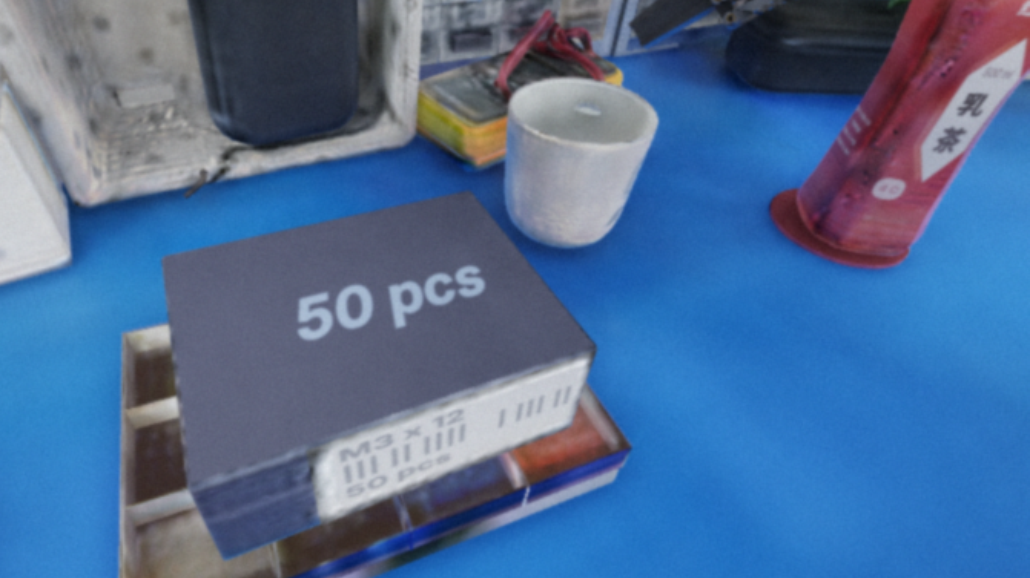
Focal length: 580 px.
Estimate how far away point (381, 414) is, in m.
0.182
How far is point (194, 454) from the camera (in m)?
0.169
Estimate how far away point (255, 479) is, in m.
0.171
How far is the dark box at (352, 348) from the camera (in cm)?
20.6
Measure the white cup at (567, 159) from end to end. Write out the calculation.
Actual size ≈ 11.2 cm
Edge pixels: (540, 241), (594, 80)
Size in pixels = √((594 - 540)² + (241 - 80)²) = 170 px
